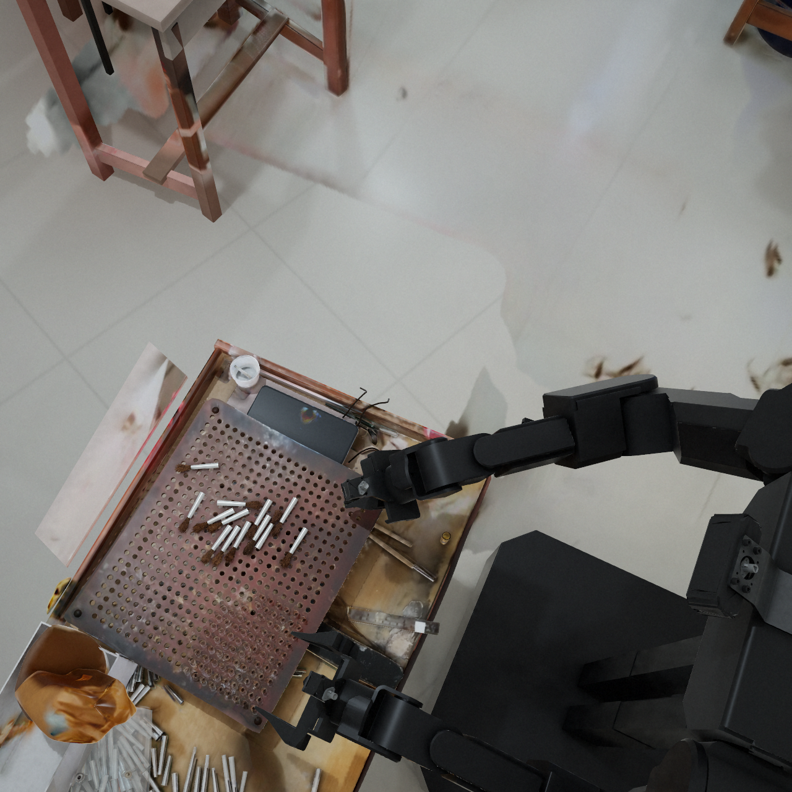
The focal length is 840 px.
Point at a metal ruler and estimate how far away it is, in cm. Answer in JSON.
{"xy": [408, 624], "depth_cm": 127.7}
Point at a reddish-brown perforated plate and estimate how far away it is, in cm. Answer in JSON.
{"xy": [223, 658], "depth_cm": 119.1}
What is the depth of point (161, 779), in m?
1.18
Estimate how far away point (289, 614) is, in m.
1.22
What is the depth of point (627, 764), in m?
1.75
